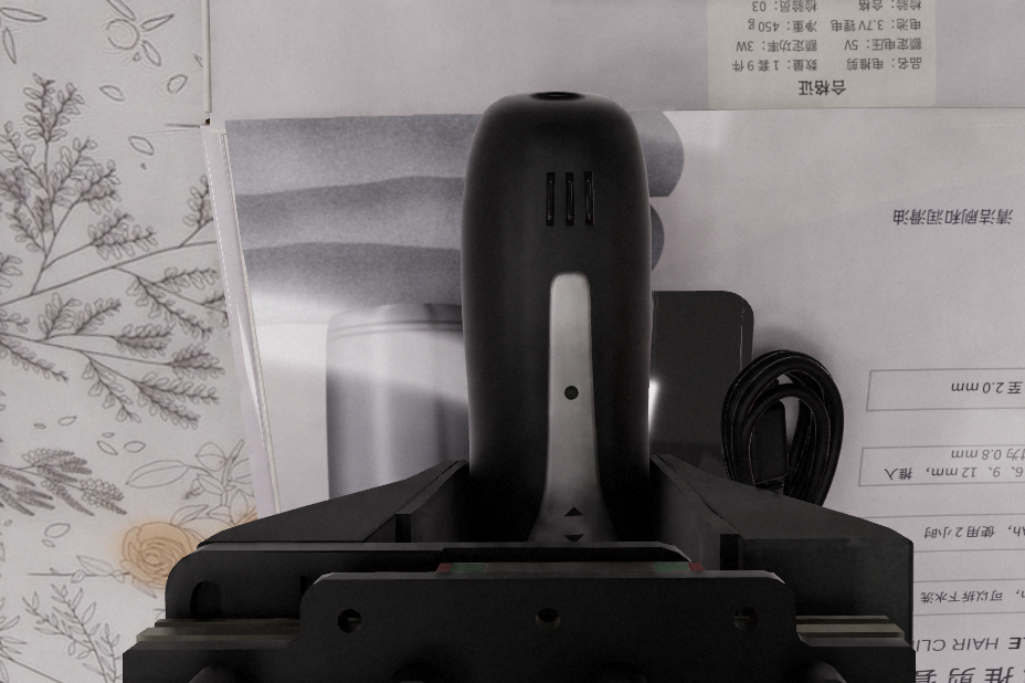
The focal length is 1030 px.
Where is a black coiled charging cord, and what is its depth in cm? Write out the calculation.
Position in the image: (761, 465)
Opposite edges: (723, 404), (842, 438)
Span in the image = sqrt((842 - 723)^2 + (438 - 404)^2) = 124 px
Real span: about 2.9 cm
Distance = focal length * real span / span in the image = 1030 * 2.9 / 124 = 24.1 cm
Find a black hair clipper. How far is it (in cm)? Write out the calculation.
Position in the image: (528, 282)
Opposite edges: (461, 317), (651, 317)
Span in the image = 651 - 461 = 190 px
Real span: about 3.2 cm
Distance = focal length * real span / span in the image = 1030 * 3.2 / 190 = 17.3 cm
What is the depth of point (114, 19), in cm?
27.4
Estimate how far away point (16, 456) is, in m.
0.323
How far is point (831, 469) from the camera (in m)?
0.237
